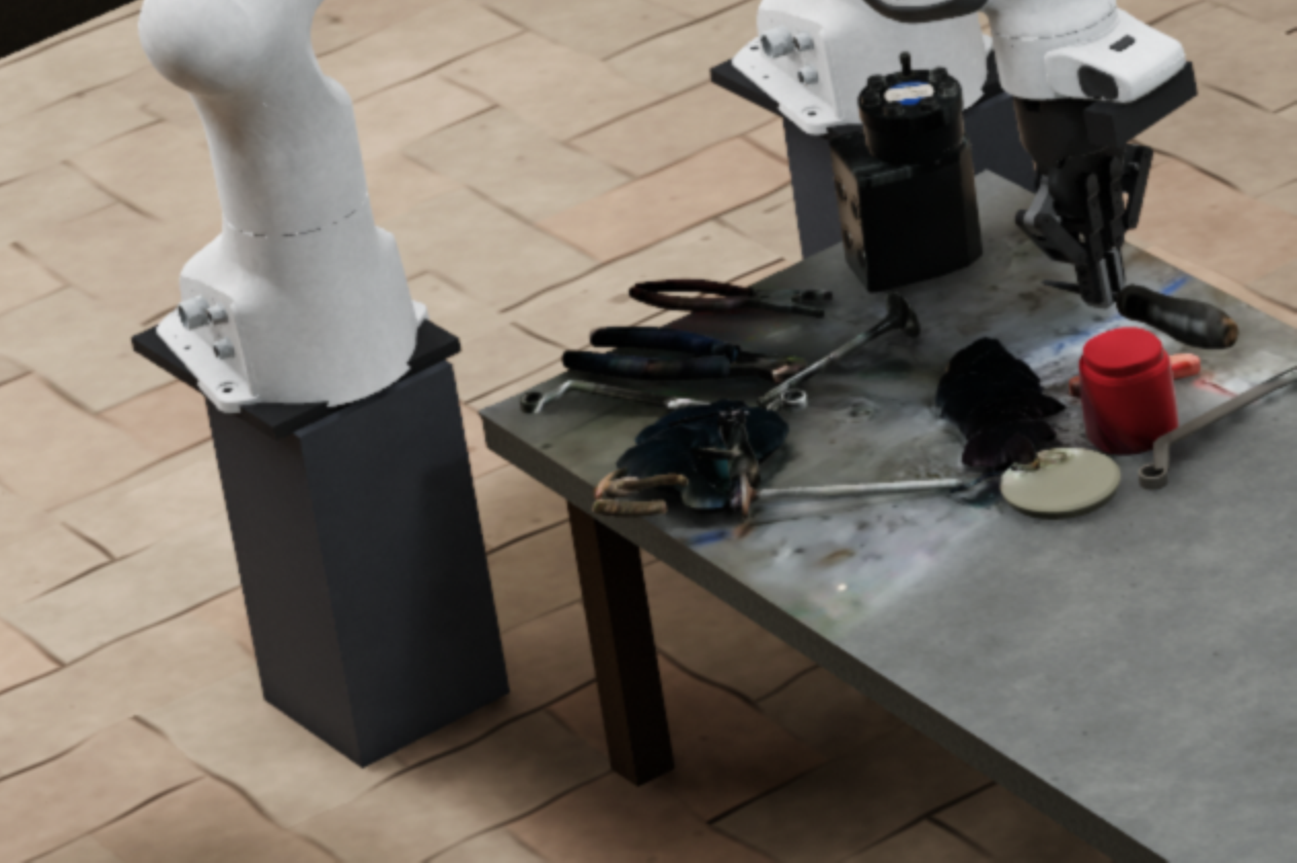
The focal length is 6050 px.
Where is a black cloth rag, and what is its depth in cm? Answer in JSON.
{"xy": [1002, 428], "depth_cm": 432.2}
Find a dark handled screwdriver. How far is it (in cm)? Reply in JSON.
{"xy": [1172, 317], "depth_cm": 416.7}
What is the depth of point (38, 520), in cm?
503.7
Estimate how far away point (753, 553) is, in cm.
425.4
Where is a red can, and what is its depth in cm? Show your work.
Pixel: (1117, 381)
Edges: (1119, 328), (1135, 453)
Size in the image = √((1135 - 1119)² + (453 - 328)²) = 126 px
True size ≈ 9.0 cm
Distance = focal length · true size / size in the image = 6050 · 9.0 / 126 = 432.1 cm
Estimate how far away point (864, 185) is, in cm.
450.2
